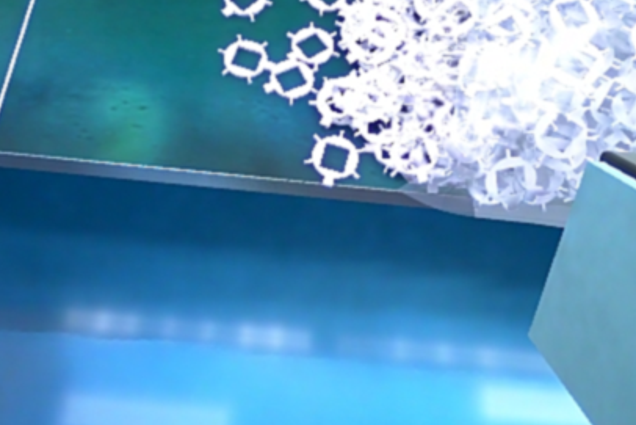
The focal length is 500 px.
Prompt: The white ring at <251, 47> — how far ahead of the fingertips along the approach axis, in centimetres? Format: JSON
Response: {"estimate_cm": 39.7}

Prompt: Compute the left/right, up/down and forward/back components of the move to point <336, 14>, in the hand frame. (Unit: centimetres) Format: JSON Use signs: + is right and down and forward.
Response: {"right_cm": 6.3, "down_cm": -0.1, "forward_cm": 43.2}

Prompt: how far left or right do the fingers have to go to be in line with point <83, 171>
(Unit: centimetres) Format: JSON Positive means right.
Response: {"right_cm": -15.7}

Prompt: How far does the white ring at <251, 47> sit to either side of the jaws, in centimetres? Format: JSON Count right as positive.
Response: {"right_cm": -1.5}

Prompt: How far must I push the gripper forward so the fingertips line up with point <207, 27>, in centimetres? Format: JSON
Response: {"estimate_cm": 41.5}

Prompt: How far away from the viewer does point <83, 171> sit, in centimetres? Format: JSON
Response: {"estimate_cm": 42.2}

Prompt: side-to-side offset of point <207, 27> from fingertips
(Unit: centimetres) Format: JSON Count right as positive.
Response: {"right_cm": -5.6}

